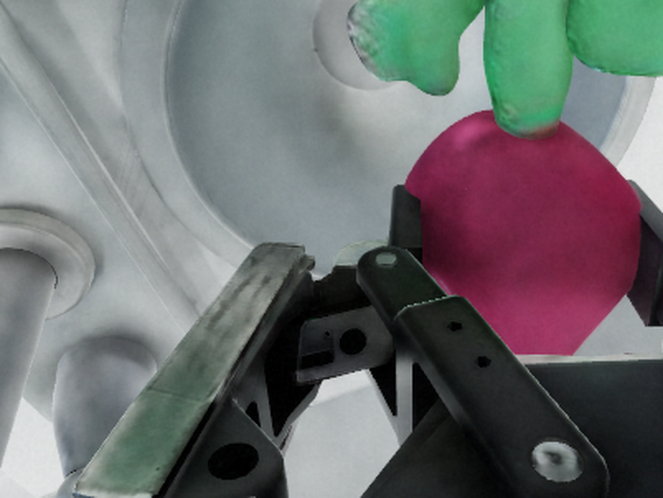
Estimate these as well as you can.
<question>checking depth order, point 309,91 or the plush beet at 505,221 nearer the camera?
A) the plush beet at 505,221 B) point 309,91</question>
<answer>A</answer>
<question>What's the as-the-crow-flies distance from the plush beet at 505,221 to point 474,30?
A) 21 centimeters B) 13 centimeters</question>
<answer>B</answer>
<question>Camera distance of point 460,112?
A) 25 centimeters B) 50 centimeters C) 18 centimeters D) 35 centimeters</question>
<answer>A</answer>
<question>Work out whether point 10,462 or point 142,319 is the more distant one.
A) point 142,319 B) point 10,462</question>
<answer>B</answer>
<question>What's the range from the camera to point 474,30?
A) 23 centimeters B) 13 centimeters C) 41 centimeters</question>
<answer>A</answer>
